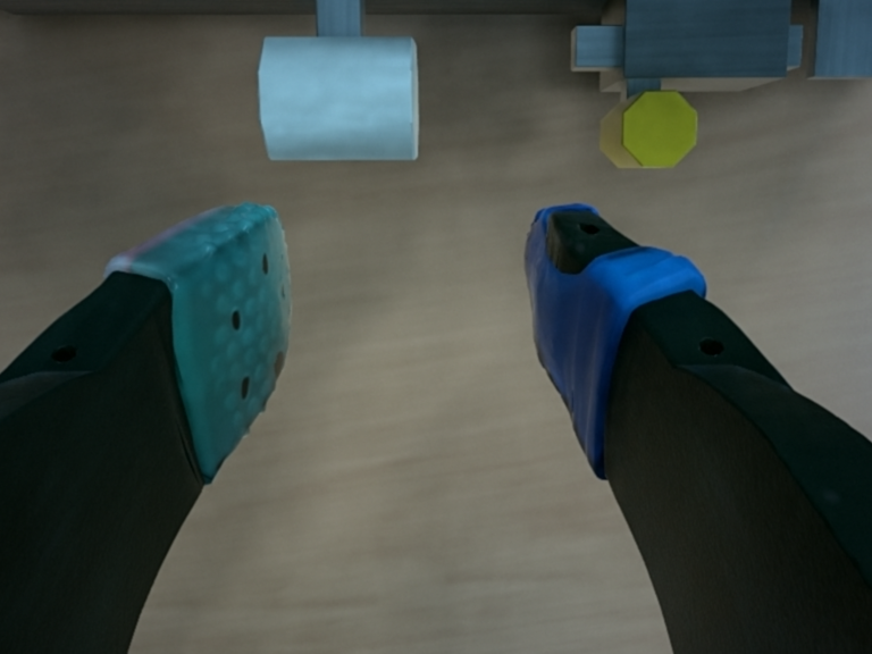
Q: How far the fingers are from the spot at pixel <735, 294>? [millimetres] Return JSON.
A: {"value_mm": 98}
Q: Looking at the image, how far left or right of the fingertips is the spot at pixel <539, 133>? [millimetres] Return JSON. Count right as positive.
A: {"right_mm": 24}
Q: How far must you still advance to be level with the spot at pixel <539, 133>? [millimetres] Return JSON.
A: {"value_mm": 66}
